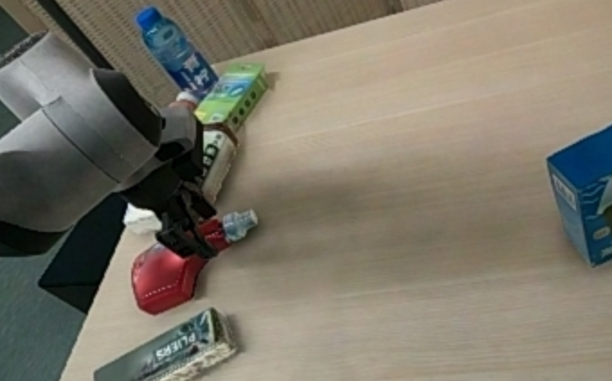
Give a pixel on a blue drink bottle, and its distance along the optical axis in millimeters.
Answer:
[173,56], 937 millimeters

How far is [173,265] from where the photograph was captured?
2.429ft

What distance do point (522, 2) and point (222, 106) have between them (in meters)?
0.546

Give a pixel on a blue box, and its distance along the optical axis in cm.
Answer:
(600,211), 45.8 cm

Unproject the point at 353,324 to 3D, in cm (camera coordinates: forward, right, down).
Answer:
(61.2, 5.8, 15.0)

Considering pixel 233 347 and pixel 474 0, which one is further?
pixel 474 0

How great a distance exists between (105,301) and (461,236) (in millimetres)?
519

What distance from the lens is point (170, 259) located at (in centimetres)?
74.9

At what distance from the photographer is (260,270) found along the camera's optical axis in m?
0.718

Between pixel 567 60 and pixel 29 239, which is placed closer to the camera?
pixel 29 239

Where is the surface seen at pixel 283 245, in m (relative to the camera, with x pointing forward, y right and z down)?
(0.726, -0.026, 0.071)

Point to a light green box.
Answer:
[234,106]

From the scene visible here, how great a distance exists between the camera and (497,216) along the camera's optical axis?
23.78 inches

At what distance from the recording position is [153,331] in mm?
738

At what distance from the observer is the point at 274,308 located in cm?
67.3

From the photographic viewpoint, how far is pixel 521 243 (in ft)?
1.877

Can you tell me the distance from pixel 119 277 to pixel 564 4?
2.642 feet

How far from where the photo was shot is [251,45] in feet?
5.290

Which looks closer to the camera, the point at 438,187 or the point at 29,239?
the point at 29,239

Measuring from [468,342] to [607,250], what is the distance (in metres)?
0.169
